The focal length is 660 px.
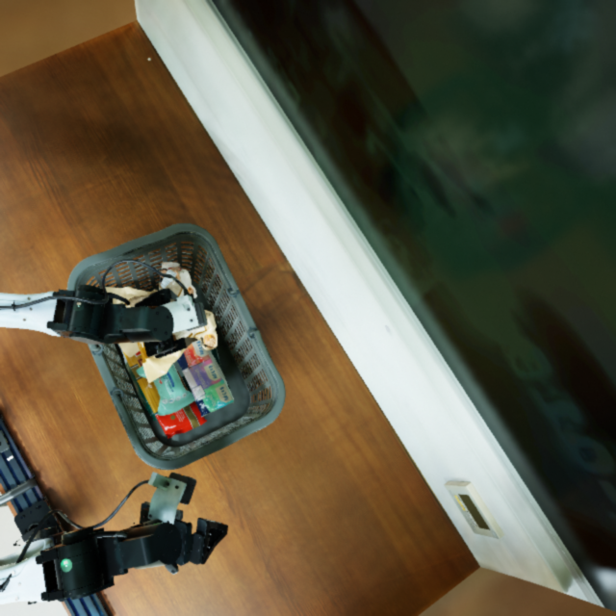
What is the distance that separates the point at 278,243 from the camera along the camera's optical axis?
5.321 ft

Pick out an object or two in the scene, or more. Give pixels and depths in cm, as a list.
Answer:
- mint green packet [176,391]: 135.3 cm
- grey plastic basket [179,452]: 127.9 cm

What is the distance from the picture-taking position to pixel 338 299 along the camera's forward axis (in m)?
1.45

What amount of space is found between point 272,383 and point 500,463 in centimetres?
45.3

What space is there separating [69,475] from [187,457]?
0.38m

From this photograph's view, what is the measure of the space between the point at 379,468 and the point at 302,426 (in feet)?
0.68

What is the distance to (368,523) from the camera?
1510 mm

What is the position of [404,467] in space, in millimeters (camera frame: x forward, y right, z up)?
(1555, 229, -378)

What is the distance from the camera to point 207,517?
4.765ft

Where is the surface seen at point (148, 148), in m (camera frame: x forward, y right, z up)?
(1.631, -0.396, 0.396)

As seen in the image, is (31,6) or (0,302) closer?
(0,302)

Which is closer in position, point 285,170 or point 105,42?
point 285,170

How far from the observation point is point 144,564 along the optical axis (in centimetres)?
88.6

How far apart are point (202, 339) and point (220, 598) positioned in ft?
1.98

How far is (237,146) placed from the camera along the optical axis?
1.52 meters

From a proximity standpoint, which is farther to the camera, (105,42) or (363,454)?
(105,42)

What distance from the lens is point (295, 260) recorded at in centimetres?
157.0

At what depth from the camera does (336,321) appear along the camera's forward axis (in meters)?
1.54
